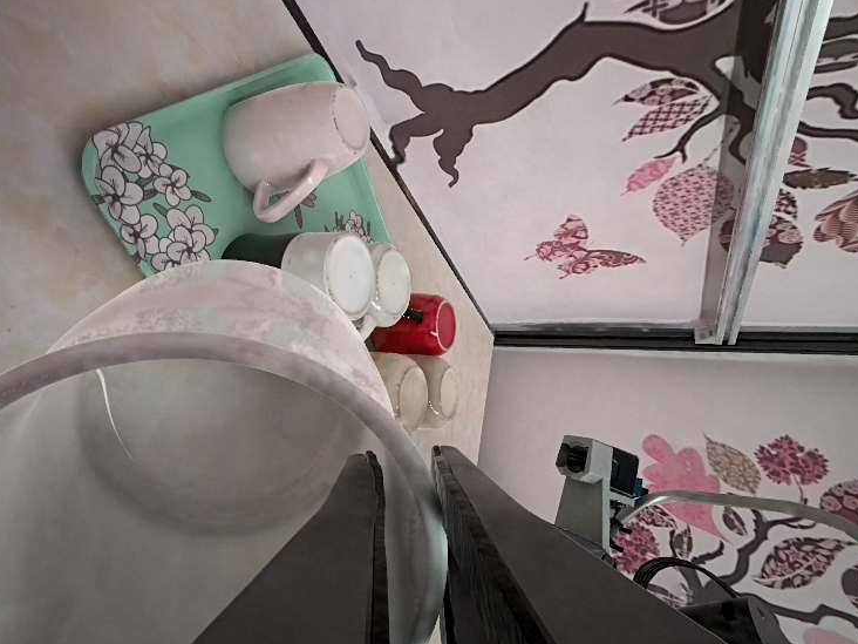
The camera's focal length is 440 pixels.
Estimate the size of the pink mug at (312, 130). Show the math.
Actual size ≈ 12.1 cm
Endpoints: (234, 173), (363, 104)
Apparent size = √((363 - 234)² + (173 - 104)²) = 146 px
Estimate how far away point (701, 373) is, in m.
0.85
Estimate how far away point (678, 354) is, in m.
0.88
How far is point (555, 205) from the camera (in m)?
0.69
